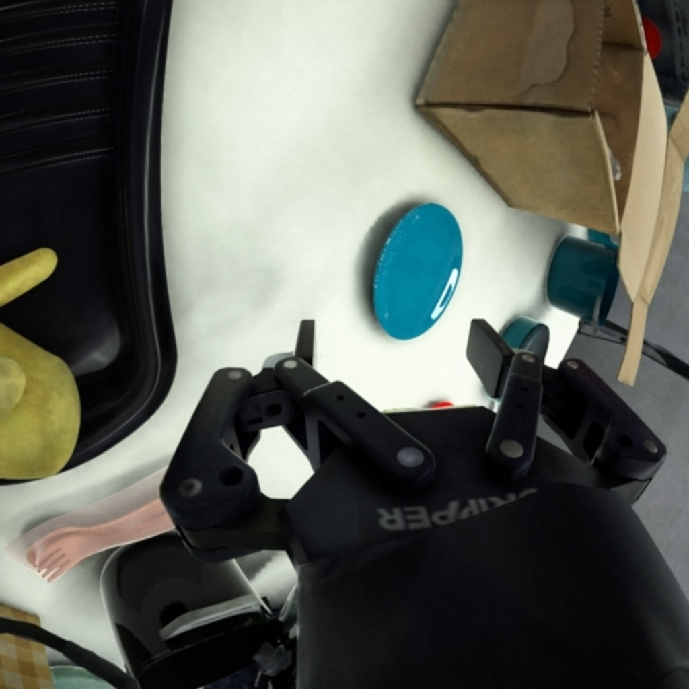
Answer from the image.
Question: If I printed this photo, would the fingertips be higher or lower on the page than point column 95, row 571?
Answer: Higher.

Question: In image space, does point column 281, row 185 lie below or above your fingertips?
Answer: Above.

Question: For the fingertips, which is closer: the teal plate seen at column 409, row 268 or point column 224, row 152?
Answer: The teal plate.

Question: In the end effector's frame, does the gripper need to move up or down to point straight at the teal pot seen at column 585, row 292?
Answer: Down.

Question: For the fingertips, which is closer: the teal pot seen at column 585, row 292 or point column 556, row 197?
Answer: Point column 556, row 197.

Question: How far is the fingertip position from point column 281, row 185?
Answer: 91mm.

